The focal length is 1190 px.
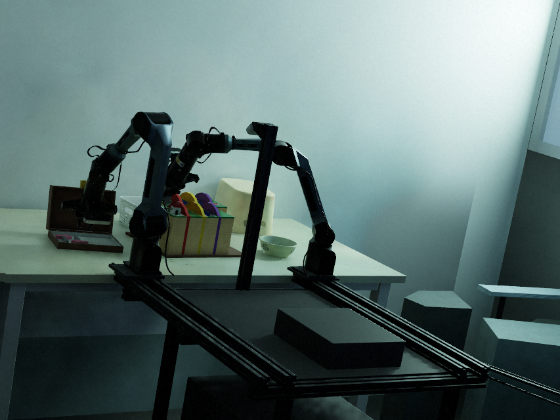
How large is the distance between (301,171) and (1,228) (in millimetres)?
925

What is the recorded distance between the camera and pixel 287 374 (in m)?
2.75

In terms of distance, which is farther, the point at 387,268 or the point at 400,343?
the point at 387,268

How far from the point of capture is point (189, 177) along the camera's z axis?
12.041 ft

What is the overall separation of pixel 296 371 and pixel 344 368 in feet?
0.46

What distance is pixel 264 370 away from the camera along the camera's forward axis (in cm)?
281.3

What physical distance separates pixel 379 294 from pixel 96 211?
1.03m

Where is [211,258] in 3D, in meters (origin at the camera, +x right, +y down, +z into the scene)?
(-0.215, 0.152, 3.719)

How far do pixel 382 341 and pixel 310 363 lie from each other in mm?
192

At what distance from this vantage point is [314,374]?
9.366ft

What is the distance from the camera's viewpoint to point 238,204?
4109 mm

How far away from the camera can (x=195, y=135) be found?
3545 millimetres

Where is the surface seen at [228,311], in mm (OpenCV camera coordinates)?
(-140, 275, 3234)

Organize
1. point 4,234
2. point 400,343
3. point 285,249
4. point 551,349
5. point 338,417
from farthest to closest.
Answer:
point 551,349
point 285,249
point 4,234
point 338,417
point 400,343

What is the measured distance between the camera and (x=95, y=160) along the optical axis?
3409 mm

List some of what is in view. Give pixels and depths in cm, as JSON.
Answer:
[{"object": "white bowl", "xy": [278, 247], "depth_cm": 385.3}]

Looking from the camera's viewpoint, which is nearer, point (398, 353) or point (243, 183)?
point (398, 353)

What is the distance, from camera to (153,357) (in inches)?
171.36
